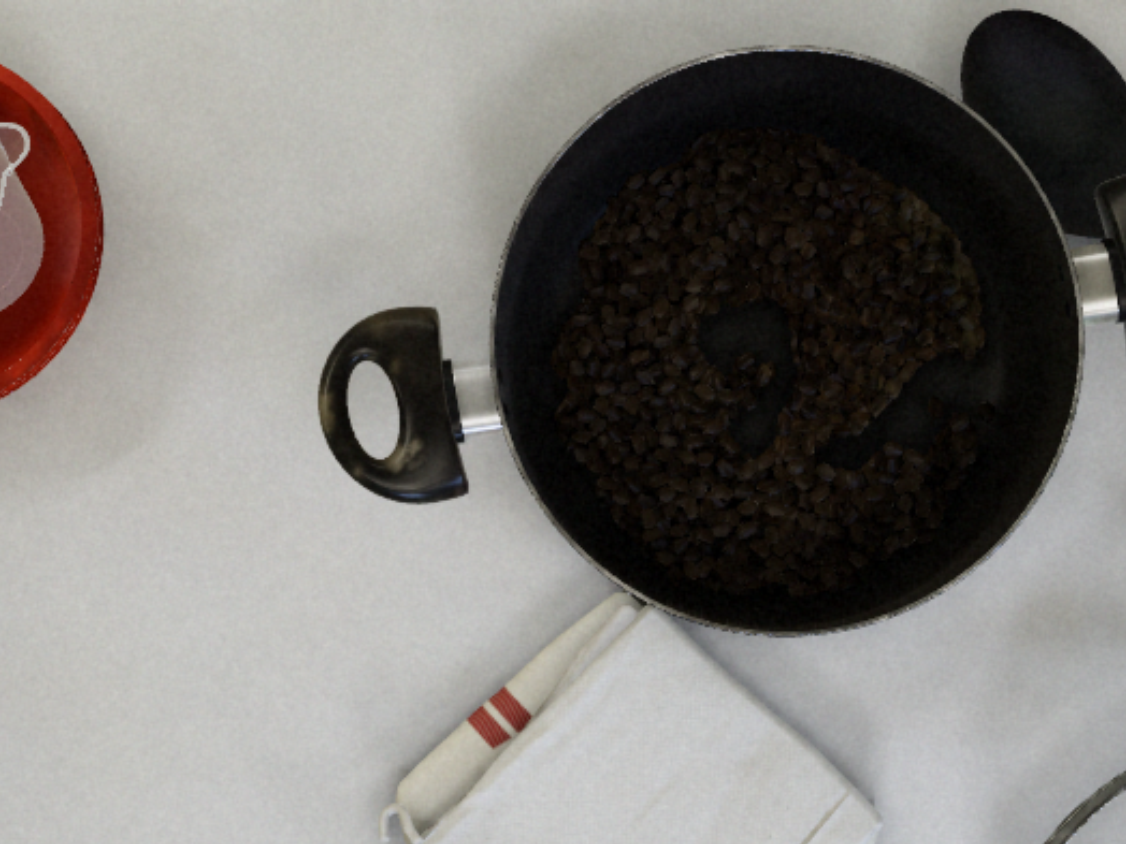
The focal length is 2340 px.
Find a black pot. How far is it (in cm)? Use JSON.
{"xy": [693, 95], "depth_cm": 102.0}
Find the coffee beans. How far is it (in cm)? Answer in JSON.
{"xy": [637, 477], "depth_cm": 105.1}
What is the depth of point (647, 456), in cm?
104.9
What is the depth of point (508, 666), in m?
1.054
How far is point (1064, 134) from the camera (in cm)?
106.3
